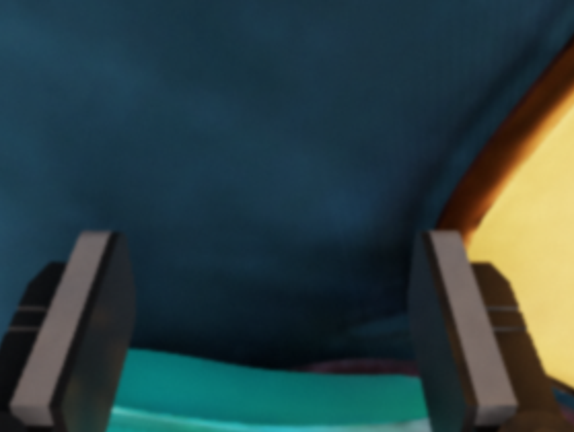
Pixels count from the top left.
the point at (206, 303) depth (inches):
6.0
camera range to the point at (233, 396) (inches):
5.7
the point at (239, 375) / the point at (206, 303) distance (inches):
0.7
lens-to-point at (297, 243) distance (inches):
5.6
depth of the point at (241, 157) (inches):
5.1
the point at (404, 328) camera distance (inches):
6.2
